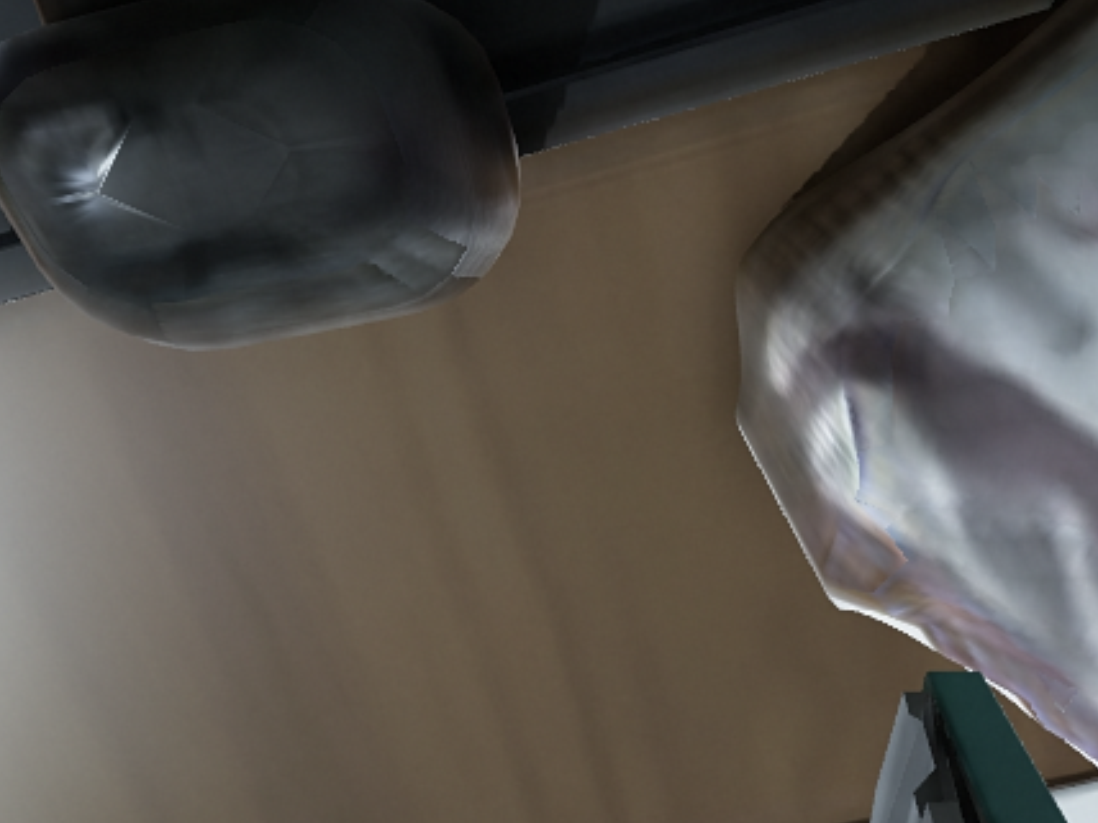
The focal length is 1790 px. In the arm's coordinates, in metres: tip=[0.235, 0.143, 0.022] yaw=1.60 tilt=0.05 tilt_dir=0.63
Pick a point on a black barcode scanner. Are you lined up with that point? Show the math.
Black barcode scanner: at (121, 121)
Spot straight below the gripper: (324, 289)
Error right in the image ≈ -0.020 m
Error up in the image ≈ 0.026 m
Image right, in the arm's axes = (cos(yaw), sin(yaw)) = (cos(1.60), sin(1.60)) = (-0.029, 1.000)
Image up, in the arm's axes = (-sin(yaw), cos(yaw)) = (-1.000, -0.029)
Move = error right × image right + error up × image up = -0.020 × (-0.029, 1.000) + 0.026 × (-1.000, -0.029) = (-0.025, -0.021) m
New position = tip + move = (0.235, 0.143) + (-0.025, -0.021) = (0.210, 0.122) m
Length of the move = √((-0.025)² + (-0.021)²) = 0.033 m
Lined up (within 0.02 m)? 0.033 ≥ 0.02, so no
